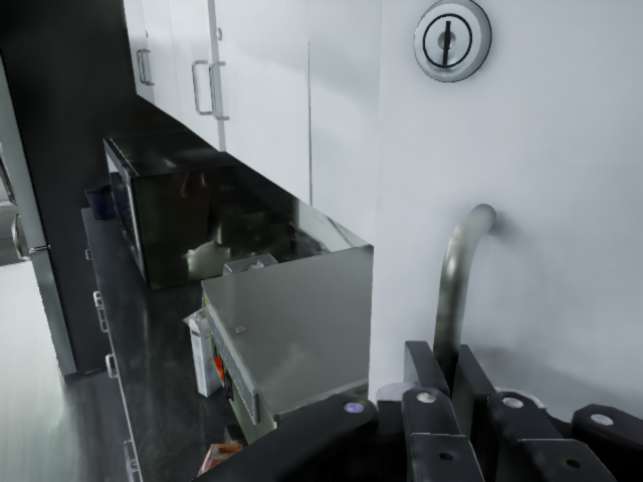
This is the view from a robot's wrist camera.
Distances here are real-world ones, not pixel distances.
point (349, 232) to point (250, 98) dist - 0.53 meters
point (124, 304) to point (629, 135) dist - 1.36 meters
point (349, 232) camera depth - 1.27 meters
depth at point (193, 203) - 1.35 meters
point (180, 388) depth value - 1.01 meters
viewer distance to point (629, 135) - 0.13 meters
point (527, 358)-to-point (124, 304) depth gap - 1.16 meters
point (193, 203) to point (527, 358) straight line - 1.27 meters
